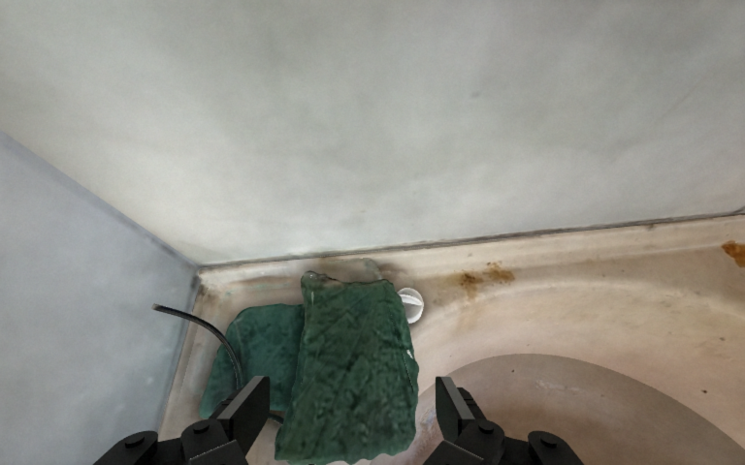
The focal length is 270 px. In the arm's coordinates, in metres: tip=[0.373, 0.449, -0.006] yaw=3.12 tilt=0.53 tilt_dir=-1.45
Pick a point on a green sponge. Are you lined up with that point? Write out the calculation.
Green sponge: at (372, 405)
Where the gripper would land: (357, 390)
Error right in the image ≈ 0.008 m
Error up in the image ≈ -0.007 m
Image right, in the arm's axes = (cos(yaw), sin(yaw)) = (cos(3.12), sin(3.12)) = (-1.000, 0.022)
Image up, in the arm's axes = (-sin(yaw), cos(yaw)) = (-0.022, -1.000)
Move = error right × image right + error up × image up = 0.008 × (-1.000, 0.022) + (-0.007) × (-0.022, -1.000) = (-0.008, 0.007) m
New position = tip + move = (0.373, 0.449) + (-0.008, 0.007) = (0.365, 0.456) m
Length of the move = √((-0.008)² + 0.007²) = 0.011 m
Lined up (within 0.02 m)? 0.011 < 0.02, so yes
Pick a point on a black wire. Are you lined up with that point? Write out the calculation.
Black wire: at (180, 315)
Where the gripper would land: (357, 390)
Error right in the image ≈ -0.100 m
Error up in the image ≈ 0.037 m
Image right, in the arm's axes = (cos(yaw), sin(yaw)) = (cos(3.12), sin(3.12)) = (-1.000, 0.022)
Image up, in the arm's axes = (-sin(yaw), cos(yaw)) = (-0.022, -1.000)
Move = error right × image right + error up × image up = -0.100 × (-1.000, 0.022) + 0.037 × (-0.022, -1.000) = (0.099, -0.039) m
New position = tip + move = (0.373, 0.449) + (0.099, -0.039) = (0.472, 0.410) m
Length of the move = √(0.099² + (-0.039)²) = 0.106 m
Lined up (within 0.02 m)? 0.106 ≥ 0.02, so no
